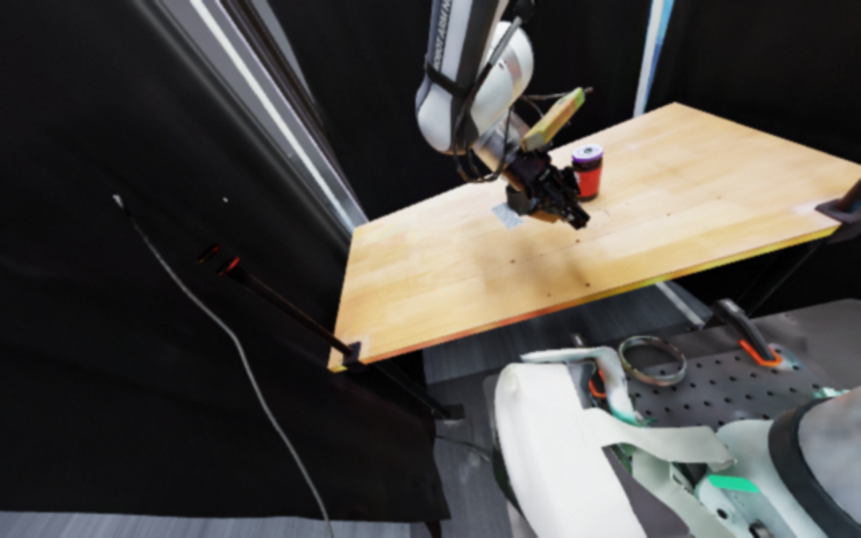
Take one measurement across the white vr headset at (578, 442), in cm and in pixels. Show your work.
True size ≈ 22.1 cm
Edge pixels: (499, 442), (722, 442)
Apparent size = 722 - 499 = 223 px
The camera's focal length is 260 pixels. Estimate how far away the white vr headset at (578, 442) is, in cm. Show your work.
Depth = focal length × true size / apparent size = 260 × 22.1 / 223 = 25.8 cm
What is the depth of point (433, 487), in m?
1.029
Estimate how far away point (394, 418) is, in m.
0.967
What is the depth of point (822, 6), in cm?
54.6
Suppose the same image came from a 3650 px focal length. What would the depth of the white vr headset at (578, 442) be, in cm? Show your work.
Depth = focal length × true size / apparent size = 3650 × 22.1 / 223 = 361.7 cm
